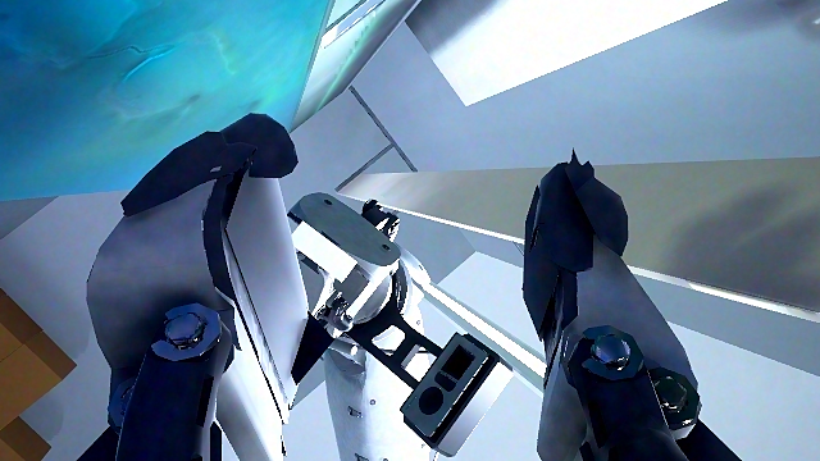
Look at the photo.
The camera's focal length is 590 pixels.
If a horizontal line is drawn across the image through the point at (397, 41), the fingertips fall below it.
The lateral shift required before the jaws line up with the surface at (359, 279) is 1.2 inches to the left.
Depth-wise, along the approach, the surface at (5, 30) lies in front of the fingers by 7.9 inches.
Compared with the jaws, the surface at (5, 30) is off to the left.
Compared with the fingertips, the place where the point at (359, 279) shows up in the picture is lower.
